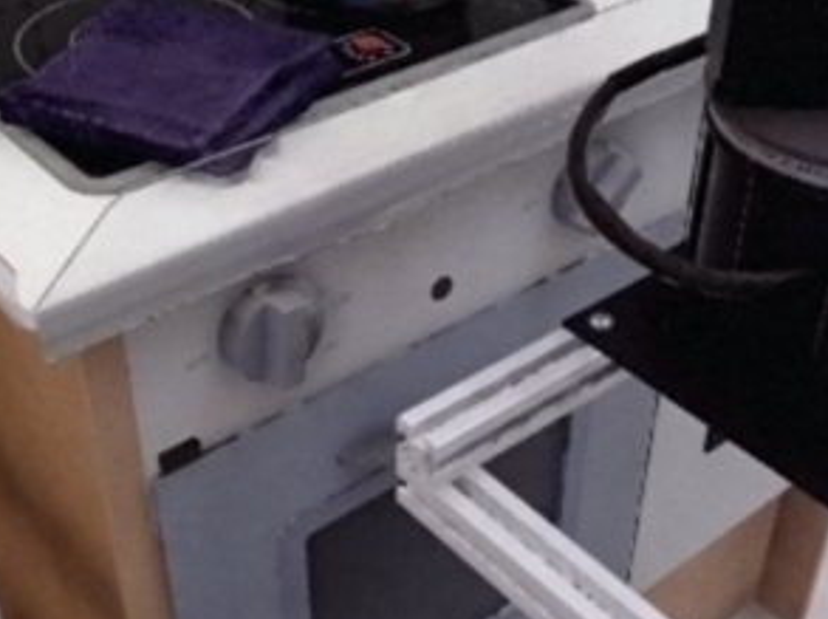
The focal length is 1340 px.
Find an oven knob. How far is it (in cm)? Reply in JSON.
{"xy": [261, 337], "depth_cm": 53.6}
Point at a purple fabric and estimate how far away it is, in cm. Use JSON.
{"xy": [221, 60], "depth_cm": 56.7}
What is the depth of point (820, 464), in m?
0.42
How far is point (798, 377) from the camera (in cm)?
42.1
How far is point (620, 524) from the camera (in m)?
0.86
